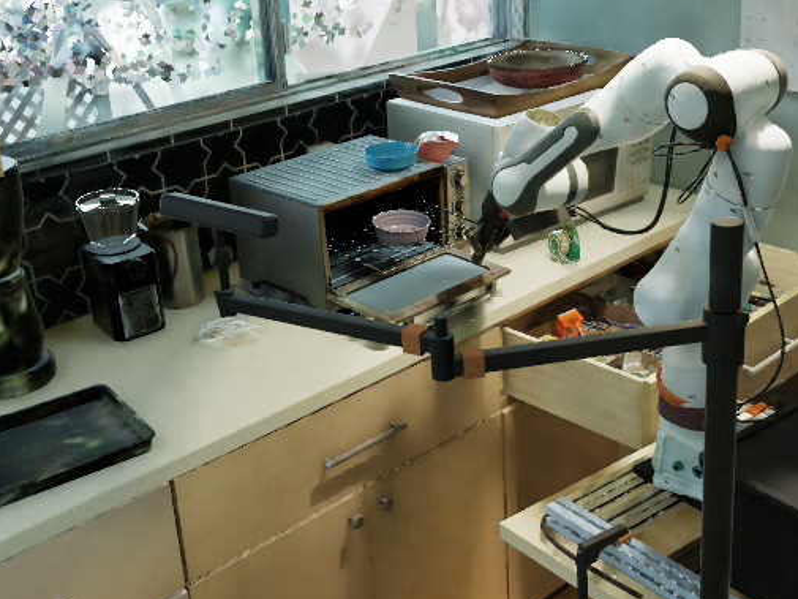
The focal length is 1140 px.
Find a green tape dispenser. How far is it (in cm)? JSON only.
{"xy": [561, 245], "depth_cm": 250.3}
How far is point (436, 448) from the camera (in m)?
2.31
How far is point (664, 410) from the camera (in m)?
1.89
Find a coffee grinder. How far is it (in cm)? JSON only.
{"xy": [138, 312], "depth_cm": 225.6}
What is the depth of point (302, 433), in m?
2.03
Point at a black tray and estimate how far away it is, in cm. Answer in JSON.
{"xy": [10, 441], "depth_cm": 192.0}
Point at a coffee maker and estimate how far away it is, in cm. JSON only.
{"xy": [13, 356], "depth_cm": 204.9}
